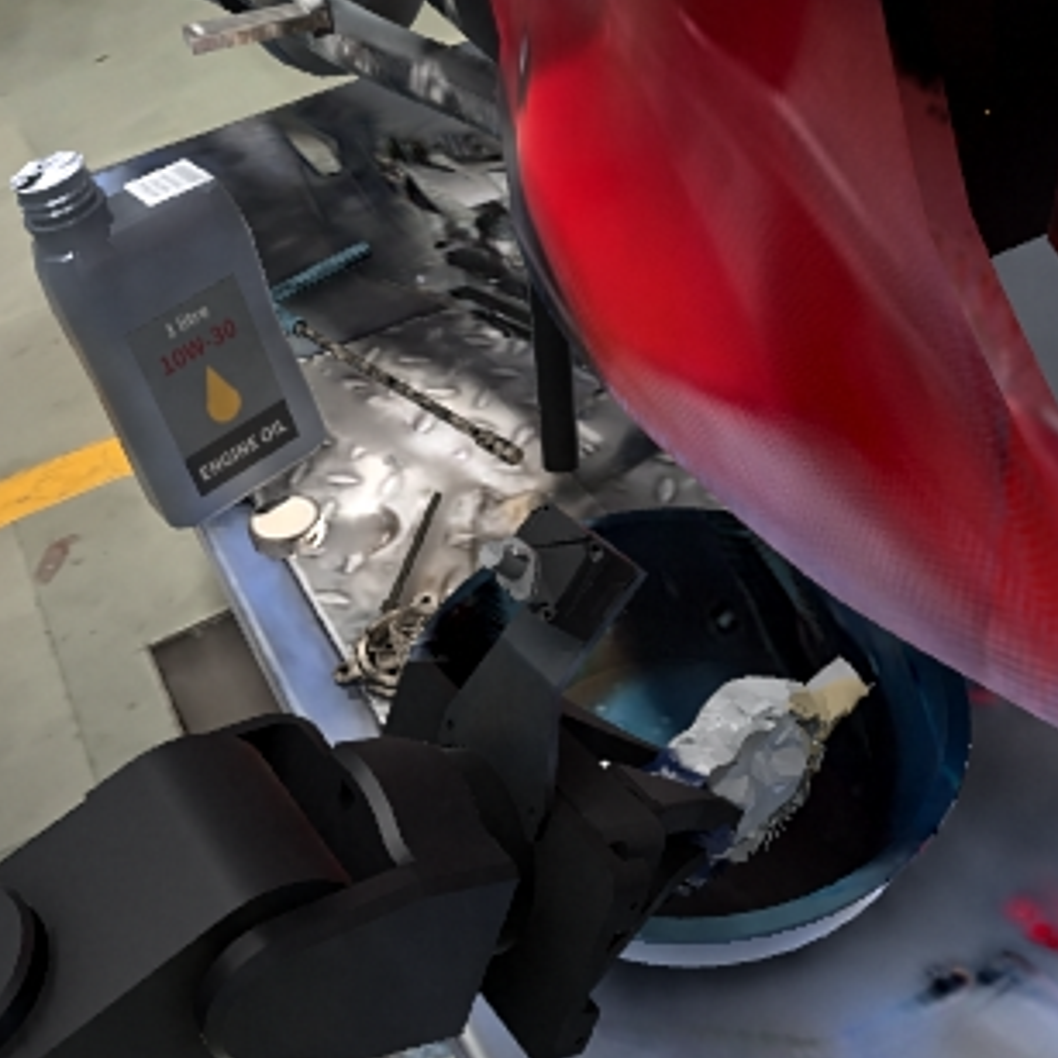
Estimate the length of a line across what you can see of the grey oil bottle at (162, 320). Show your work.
Physical span ≈ 11.2 cm
Endpoints: (79, 362), (261, 271)
Span in the image = √((261 − 79)² + (362 − 271)²) = 203 px
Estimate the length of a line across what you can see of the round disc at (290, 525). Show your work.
Physical span ≈ 4.4 cm
Endpoints: (248, 525), (323, 525)
Span in the image = 323 − 248 = 75 px
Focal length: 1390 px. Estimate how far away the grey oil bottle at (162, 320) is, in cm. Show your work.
Distance from the camera = focal length × physical span ÷ span in the image = 1390 × 11.2 ÷ 203 = 76.7 cm
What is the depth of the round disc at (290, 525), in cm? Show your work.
Distance from the camera = focal length × physical span ÷ span in the image = 1390 × 4.4 ÷ 75 = 81.5 cm
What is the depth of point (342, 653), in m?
0.714
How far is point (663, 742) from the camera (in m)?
0.618
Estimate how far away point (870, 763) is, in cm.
58.3
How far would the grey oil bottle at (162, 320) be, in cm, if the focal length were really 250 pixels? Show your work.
Distance from the camera = focal length × physical span ÷ span in the image = 250 × 11.2 ÷ 203 = 13.8 cm
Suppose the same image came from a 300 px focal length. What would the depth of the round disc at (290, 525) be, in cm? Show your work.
Distance from the camera = focal length × physical span ÷ span in the image = 300 × 4.4 ÷ 75 = 17.6 cm
